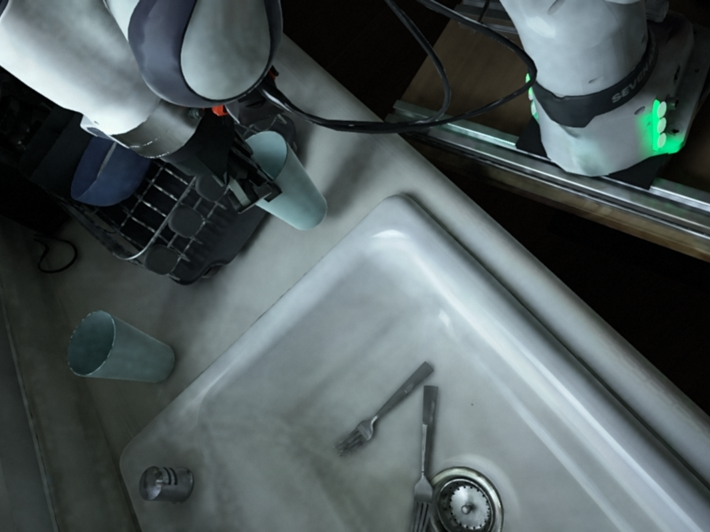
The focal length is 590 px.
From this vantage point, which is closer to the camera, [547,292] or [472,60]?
[547,292]

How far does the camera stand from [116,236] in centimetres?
102.8

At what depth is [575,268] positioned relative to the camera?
1.562 meters

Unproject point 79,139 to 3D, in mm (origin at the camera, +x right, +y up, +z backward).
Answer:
(-460, 211, -968)

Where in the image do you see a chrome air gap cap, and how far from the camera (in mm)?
(172, 491), 724 mm

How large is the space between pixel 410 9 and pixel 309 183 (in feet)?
5.558

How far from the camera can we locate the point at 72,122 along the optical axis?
0.947m

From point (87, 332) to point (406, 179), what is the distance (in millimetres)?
483

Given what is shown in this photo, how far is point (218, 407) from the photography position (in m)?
0.804

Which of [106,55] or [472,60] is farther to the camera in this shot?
[472,60]

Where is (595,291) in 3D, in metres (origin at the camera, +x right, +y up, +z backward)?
(0.610, -0.065, -1.517)

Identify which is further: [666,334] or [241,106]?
[666,334]

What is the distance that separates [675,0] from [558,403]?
0.570 m

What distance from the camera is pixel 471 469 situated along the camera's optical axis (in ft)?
2.624

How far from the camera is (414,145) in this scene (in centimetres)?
90.5

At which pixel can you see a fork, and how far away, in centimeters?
(416, 378), 86.8 centimeters

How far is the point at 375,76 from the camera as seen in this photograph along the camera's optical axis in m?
2.142

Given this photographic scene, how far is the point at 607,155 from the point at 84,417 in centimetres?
81.5

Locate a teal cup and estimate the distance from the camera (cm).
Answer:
(130, 358), 77.3 cm

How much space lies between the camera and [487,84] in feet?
2.898
